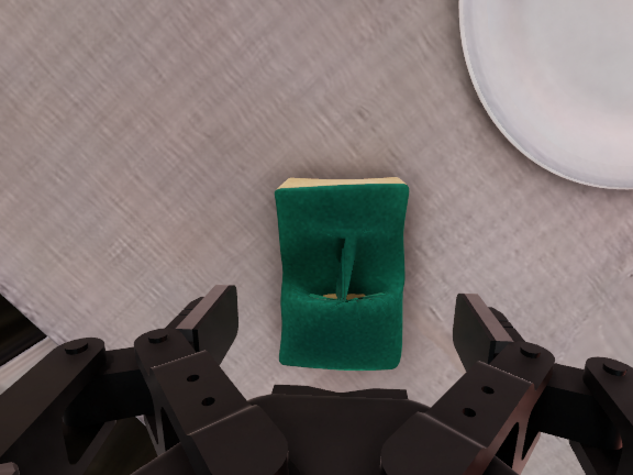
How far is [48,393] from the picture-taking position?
0.284 ft

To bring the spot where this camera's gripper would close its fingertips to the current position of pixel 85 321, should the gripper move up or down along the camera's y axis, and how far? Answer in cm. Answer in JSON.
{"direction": "down", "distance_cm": 2.2}

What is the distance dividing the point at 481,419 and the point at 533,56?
0.174 metres

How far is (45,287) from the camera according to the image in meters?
0.231

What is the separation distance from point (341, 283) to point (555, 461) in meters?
0.192

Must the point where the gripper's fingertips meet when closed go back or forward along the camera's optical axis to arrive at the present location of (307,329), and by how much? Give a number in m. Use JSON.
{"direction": "forward", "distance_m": 0.033}

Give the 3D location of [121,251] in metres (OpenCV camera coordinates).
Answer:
(-0.108, 0.008, 0.221)

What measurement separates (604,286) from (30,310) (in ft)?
1.081

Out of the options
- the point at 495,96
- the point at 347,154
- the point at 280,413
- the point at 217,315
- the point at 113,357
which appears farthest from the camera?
the point at 347,154

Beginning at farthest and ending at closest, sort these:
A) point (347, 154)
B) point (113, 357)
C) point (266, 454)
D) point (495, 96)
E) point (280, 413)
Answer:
1. point (347, 154)
2. point (495, 96)
3. point (113, 357)
4. point (280, 413)
5. point (266, 454)

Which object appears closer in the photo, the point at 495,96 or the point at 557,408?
the point at 557,408

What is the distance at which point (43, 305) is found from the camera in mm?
234

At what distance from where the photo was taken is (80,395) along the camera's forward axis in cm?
10.1

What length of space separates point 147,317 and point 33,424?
15.8 cm

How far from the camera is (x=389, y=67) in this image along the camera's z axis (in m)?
0.183

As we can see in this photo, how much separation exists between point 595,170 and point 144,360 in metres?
0.203

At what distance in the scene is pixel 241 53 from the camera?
0.189 m

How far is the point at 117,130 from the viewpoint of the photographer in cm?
20.5

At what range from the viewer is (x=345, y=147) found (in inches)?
7.67

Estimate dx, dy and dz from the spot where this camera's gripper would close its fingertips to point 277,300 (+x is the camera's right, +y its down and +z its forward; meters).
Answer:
(-0.034, 0.009, 0.068)

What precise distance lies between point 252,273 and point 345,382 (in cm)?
8.7

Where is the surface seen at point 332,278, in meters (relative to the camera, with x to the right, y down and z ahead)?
(0.008, 0.020, 0.187)

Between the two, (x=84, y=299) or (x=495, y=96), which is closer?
(x=495, y=96)

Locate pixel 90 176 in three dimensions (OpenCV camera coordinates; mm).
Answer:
(-119, -32, 212)

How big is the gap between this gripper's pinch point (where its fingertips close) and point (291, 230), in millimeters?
44

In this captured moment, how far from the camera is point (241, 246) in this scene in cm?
21.5

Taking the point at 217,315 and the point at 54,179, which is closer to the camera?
the point at 217,315
